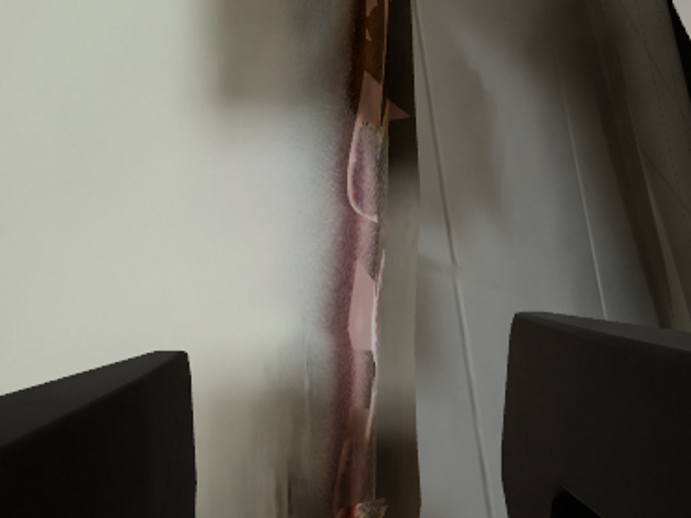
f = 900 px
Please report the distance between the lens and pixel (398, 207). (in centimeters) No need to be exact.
14 cm

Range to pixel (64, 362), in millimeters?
117 mm

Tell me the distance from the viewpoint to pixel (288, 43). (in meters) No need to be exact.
0.12 m

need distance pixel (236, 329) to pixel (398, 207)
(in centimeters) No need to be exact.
4 cm

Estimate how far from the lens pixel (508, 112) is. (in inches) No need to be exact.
16 in

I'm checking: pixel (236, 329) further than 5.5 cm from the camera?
yes

